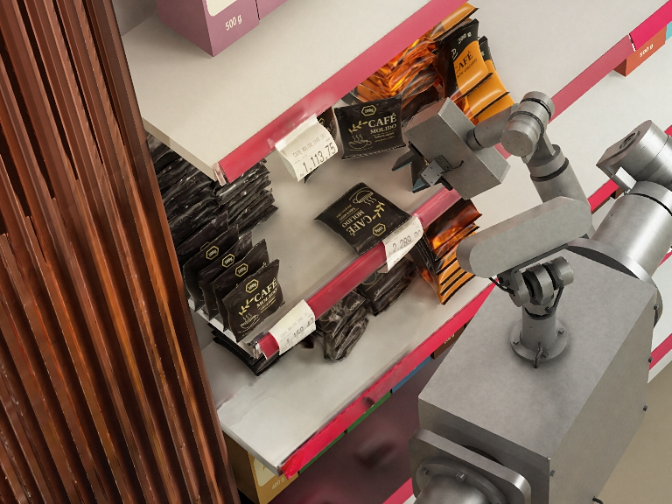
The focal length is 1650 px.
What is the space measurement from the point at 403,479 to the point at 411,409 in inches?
6.52

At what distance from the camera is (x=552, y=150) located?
2.43m

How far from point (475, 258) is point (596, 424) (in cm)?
30.6

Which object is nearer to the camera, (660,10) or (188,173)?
(188,173)

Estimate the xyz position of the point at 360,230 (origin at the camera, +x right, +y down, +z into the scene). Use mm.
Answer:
(41, -35, 2688)

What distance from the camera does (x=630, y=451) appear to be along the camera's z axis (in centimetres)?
389.5

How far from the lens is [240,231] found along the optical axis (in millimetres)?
2707

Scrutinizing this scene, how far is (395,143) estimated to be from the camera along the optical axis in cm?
279.9

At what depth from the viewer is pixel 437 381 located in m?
1.94

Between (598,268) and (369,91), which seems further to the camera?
(369,91)

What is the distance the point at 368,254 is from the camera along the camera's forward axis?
2.69m

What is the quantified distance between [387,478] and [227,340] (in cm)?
50.6

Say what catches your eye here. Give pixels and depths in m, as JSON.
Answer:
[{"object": "orange coffee bag", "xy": [452, 58], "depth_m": 2.808}, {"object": "red price rail", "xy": [328, 297], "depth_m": 2.652}]

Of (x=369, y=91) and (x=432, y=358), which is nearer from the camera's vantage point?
(x=369, y=91)

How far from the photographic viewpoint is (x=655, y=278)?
4.06 m

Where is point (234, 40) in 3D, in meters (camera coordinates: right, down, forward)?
(-0.149, -0.309, 2.406)

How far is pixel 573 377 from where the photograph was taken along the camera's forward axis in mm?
1925

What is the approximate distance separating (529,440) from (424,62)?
108.2 cm
